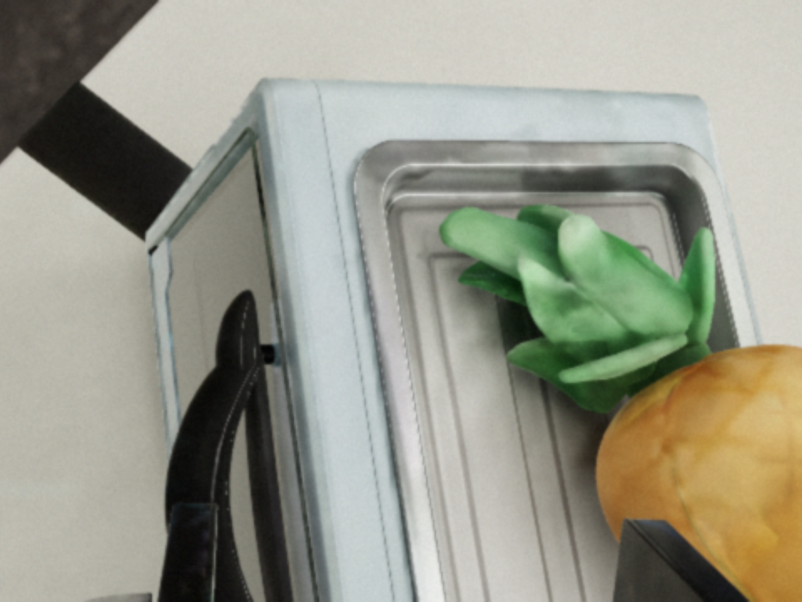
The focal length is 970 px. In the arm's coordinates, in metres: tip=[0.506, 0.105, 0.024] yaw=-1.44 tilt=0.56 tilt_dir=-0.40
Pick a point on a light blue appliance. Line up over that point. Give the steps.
Light blue appliance: at (268, 249)
Spot straight below the gripper: (204, 551)
Gap right in the picture ≈ 0.016 m
Gap up in the picture ≈ 0.093 m
Picture right, in the arm's axes = (cos(yaw), sin(yaw)) = (cos(-1.44), sin(-1.44)) = (0.130, -0.991)
Picture up, in the arm's axes = (-sin(yaw), cos(yaw)) = (0.991, 0.130)
Move = gap right · picture right + gap up · picture up = 0.016 · (0.130, -0.991) + 0.093 · (0.991, 0.130) = (0.094, -0.004) m
Goal = tip + move = (0.506, 0.105) + (0.094, -0.004) = (0.600, 0.101) m
Length of the move = √(0.094² + (-0.004)²) = 0.094 m
Lined up before moving (within 0.02 m)? 0.094 ≥ 0.02, so no
